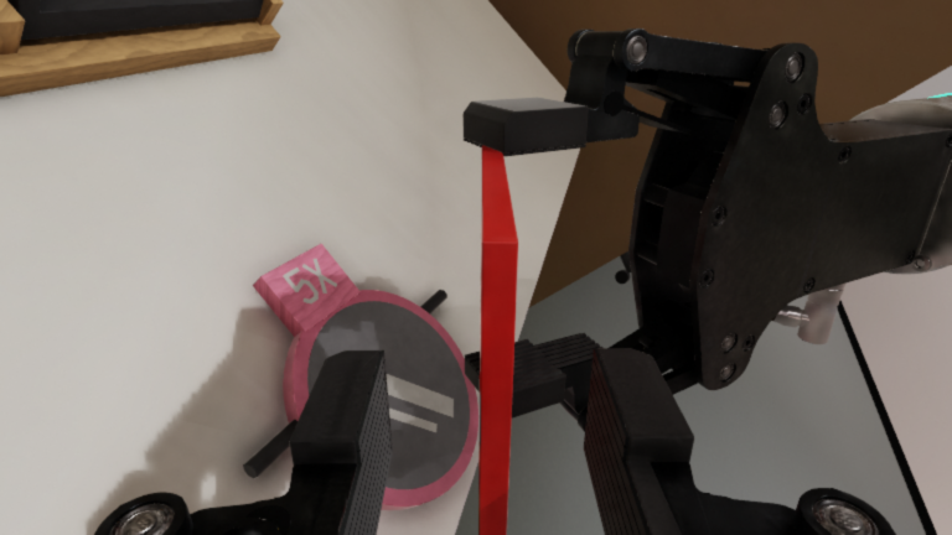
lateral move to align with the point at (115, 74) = Left by 147 mm
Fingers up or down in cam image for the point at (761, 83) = Up
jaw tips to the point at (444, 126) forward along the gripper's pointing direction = 324 mm
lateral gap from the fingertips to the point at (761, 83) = Right by 60 mm
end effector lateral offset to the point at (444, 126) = Left by 24 mm
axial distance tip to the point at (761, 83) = 60 mm
